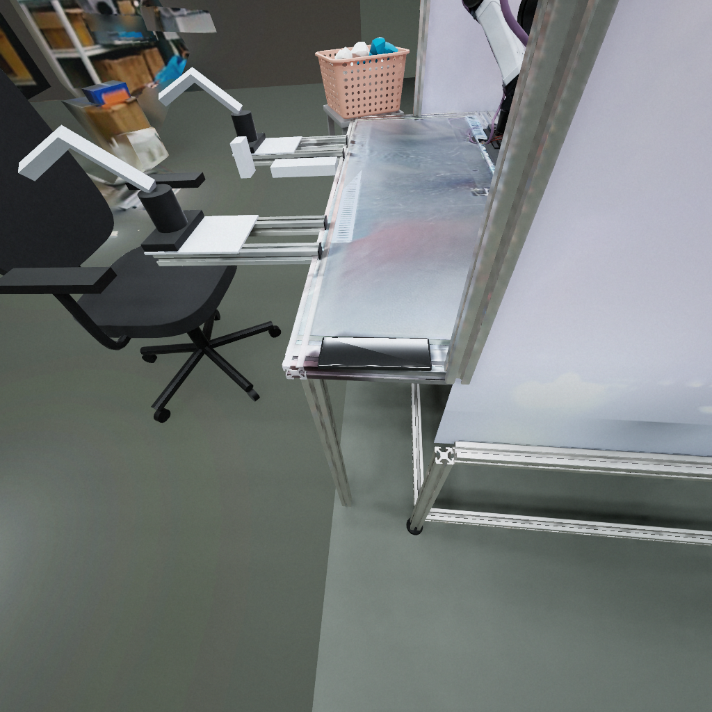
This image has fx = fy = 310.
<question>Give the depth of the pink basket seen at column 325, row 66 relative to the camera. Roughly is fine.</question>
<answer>approximately 117 cm</answer>
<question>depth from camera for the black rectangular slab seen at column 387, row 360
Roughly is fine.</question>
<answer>approximately 41 cm</answer>
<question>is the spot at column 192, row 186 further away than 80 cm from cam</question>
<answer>yes</answer>
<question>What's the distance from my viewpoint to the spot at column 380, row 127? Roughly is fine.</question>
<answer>approximately 110 cm</answer>
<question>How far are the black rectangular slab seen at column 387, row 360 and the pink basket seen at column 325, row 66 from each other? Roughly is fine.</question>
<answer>approximately 134 cm</answer>
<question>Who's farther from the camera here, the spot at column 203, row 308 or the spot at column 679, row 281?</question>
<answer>the spot at column 203, row 308</answer>
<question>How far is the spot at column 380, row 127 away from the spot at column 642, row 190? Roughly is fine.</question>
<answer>approximately 113 cm</answer>
